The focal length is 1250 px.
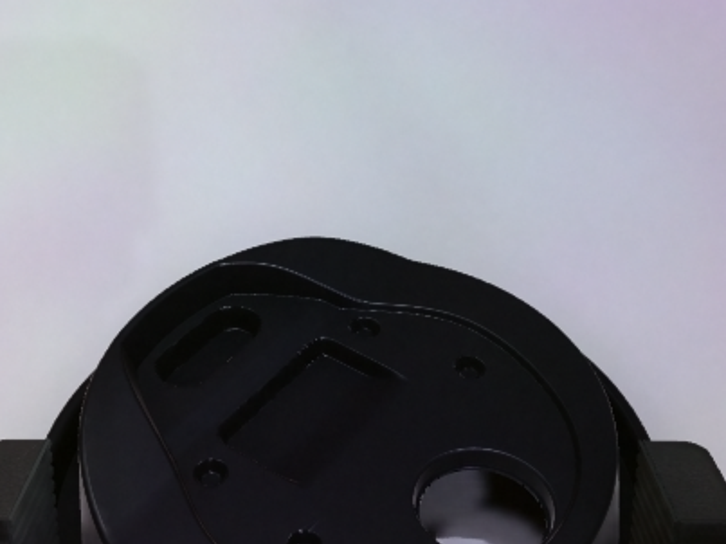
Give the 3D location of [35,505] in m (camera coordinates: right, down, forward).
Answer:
(-0.037, 0.026, 0.143)

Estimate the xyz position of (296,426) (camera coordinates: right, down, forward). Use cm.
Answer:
(-0.9, 2.1, 17.3)

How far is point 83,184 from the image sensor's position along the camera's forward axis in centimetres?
24.4

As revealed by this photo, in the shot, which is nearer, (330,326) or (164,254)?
(330,326)

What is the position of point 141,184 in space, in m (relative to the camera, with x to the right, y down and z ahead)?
(-0.043, -0.017, 0.245)

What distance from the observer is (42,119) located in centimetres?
26.2

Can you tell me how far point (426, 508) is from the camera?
184 millimetres

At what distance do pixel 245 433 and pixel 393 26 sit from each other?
147mm

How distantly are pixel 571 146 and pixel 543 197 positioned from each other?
0.75 inches

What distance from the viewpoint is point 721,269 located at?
226 millimetres

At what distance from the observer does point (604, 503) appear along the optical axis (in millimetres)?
159

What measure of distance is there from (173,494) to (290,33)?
15.6 centimetres

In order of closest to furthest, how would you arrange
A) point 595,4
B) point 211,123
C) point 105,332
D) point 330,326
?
point 330,326 < point 105,332 < point 211,123 < point 595,4

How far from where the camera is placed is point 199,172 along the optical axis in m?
0.248

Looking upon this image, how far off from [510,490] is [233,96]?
119 millimetres

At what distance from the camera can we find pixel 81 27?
292mm

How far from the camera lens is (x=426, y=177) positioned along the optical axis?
0.247m

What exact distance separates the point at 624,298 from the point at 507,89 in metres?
0.070

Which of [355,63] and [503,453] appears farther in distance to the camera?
[355,63]

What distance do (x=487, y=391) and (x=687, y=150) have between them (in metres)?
0.102

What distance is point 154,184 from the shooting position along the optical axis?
0.245 m

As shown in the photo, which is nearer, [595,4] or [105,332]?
[105,332]

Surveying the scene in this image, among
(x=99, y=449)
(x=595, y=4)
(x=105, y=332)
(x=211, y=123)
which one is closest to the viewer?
(x=99, y=449)
